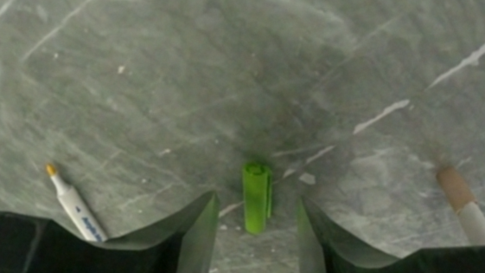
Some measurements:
How much do the fingers need to go left or right to get in line with the brown pen cap at [450, 178]?
right 100 mm

Please report the distance between the fingertips and the green pen cap at [257, 178].
7 mm

How far does the brown pen cap at [450, 178] lie from the point of view of this shot?
142 mm

